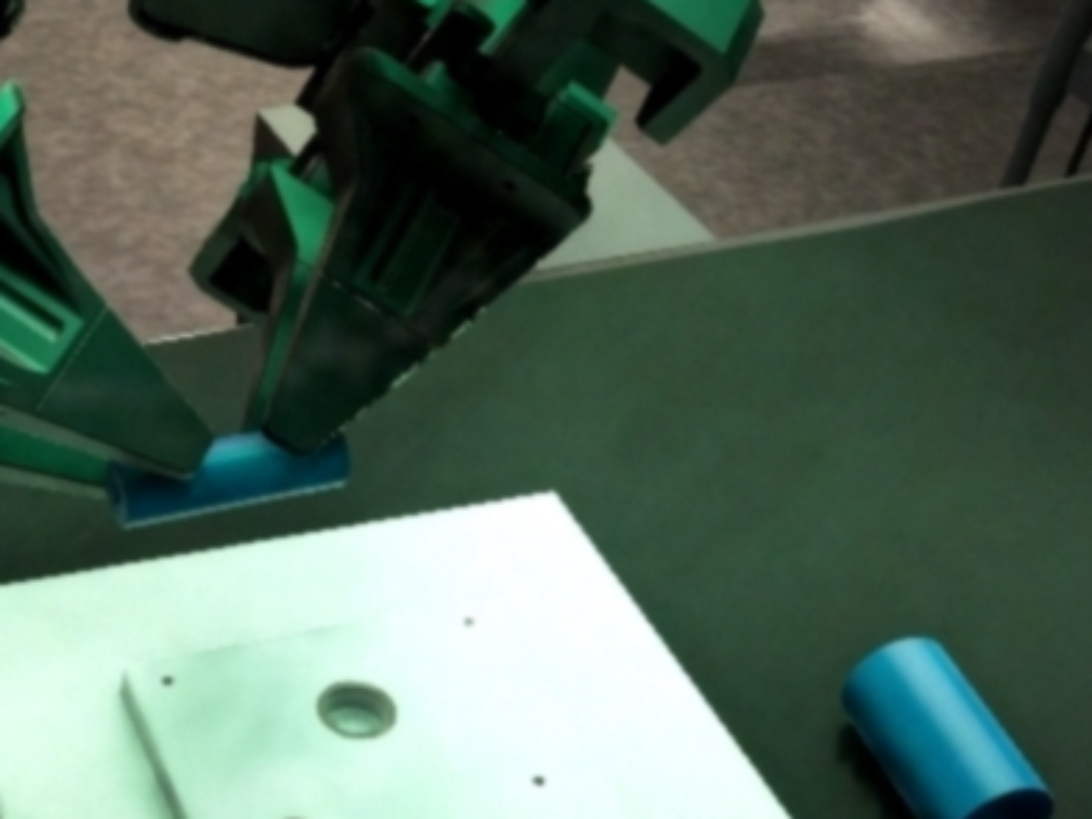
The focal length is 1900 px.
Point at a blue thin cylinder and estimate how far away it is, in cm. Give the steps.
Location: (135, 505)
Endpoints: (106, 496), (347, 449)
Size in pixels = √((347 - 106)² + (496 - 449)²) = 246 px
Real size ≈ 5.1 cm
Depth = focal length · real size / size in pixels = 1900 · 5.1 / 246 = 39.4 cm
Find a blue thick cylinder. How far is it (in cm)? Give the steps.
Location: (956, 798)
Endpoints: (897, 787), (994, 717)
Size in pixels = √((994 - 897)² + (787 - 717)²) = 120 px
Real size ≈ 3.2 cm
Depth = focal length · real size / size in pixels = 1900 · 3.2 / 120 = 50.7 cm
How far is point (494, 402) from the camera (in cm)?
65.1
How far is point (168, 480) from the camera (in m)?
0.380
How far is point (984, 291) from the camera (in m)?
0.750
